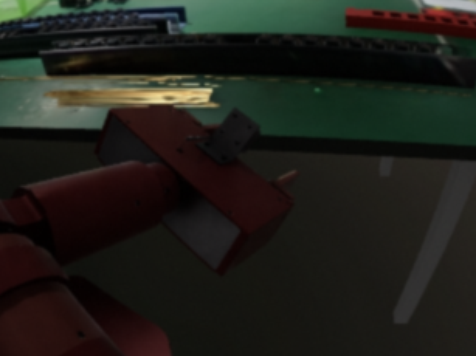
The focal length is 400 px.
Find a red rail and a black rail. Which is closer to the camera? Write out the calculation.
Red rail: at (369, 20), depth ≈ 88.8 cm
Black rail: at (428, 67), depth ≈ 66.7 cm
Compare the depths: 66.7 < 88.8
Closer: black rail
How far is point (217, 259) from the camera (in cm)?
25.4
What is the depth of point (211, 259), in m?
0.257
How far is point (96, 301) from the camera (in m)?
0.906
